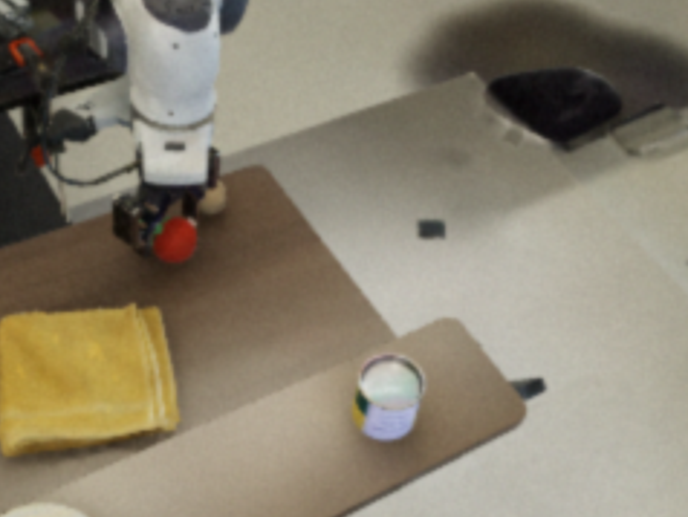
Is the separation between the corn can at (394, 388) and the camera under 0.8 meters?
No

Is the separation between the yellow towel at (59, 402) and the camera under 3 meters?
Yes

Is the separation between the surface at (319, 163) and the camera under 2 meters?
No

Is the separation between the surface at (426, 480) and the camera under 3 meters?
Yes

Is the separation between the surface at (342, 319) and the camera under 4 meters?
Yes

